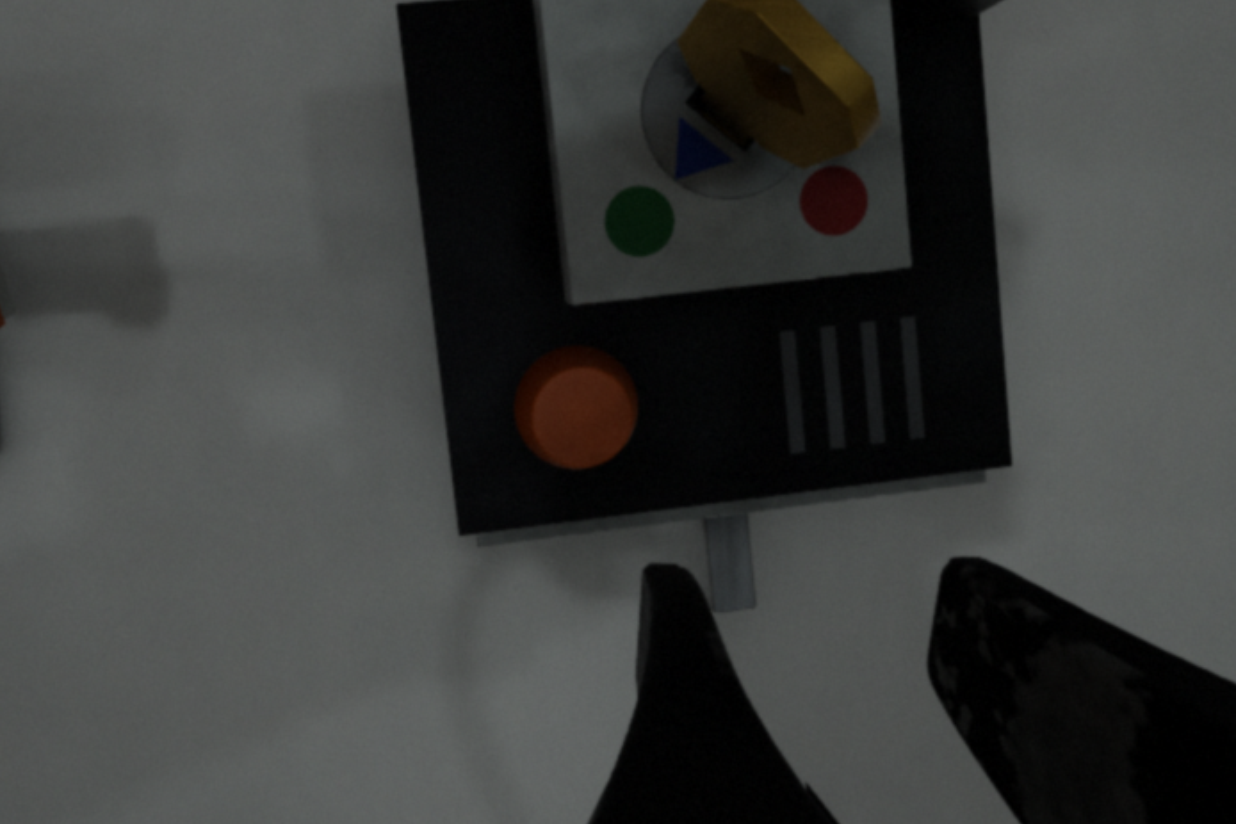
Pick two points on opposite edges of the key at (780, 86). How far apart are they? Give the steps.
True span ≈ 2.8 cm
Edge pixels: (701, 7), (846, 152)
Span in pixels = sqrt((846 - 701)^2 + (152 - 7)^2) = 205 px
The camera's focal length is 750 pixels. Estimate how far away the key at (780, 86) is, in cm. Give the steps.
Depth = focal length * true span / span in pixels = 750 * 2.8 / 205 = 10.2 cm
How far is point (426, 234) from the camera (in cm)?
14.0
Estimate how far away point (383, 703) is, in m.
0.202
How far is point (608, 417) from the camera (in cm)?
13.3
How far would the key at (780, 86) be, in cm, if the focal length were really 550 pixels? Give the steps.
Depth = focal length * true span / span in pixels = 550 * 2.8 / 205 = 7.5 cm
